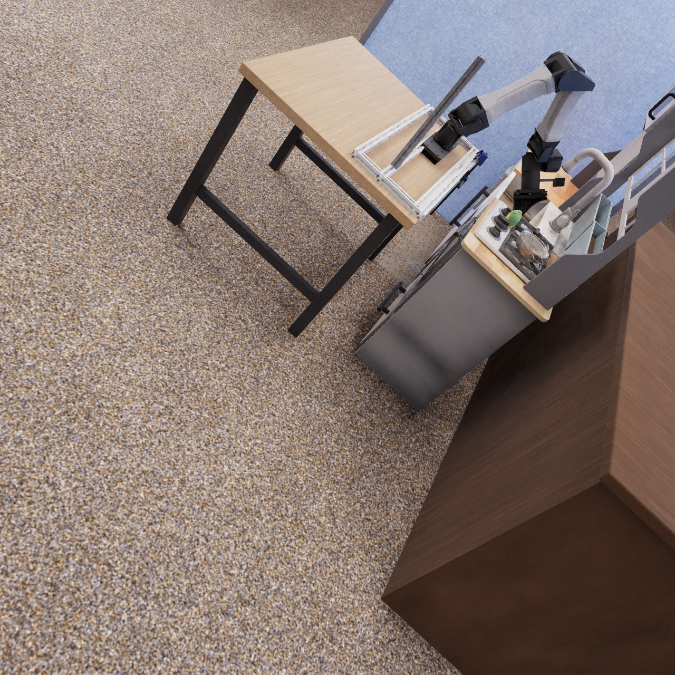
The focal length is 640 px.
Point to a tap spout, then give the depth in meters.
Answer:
(571, 166), 1.944 meters

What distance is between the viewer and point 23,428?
49.20 inches

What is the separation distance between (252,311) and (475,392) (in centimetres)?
83.5

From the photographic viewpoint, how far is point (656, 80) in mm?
2225

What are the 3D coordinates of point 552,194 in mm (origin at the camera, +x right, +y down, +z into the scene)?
(743, -493, 2200)

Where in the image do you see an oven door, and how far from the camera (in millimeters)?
(387, 312), 1937 millimeters

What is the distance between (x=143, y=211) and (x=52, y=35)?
0.75 meters

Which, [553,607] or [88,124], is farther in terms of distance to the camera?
[88,124]

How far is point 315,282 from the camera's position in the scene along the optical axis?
6.731 feet

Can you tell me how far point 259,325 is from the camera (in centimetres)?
179.0

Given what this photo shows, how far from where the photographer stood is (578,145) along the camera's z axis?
2.42 metres

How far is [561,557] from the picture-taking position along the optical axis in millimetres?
1200

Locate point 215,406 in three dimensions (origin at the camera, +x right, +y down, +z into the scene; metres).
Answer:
(-0.296, 0.168, 1.541)

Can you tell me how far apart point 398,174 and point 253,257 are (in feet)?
1.83

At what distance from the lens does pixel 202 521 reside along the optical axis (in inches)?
53.06

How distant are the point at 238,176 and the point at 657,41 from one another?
1500mm

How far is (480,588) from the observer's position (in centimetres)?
133.0

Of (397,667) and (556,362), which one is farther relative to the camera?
(556,362)

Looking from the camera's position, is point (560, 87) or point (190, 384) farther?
point (560, 87)
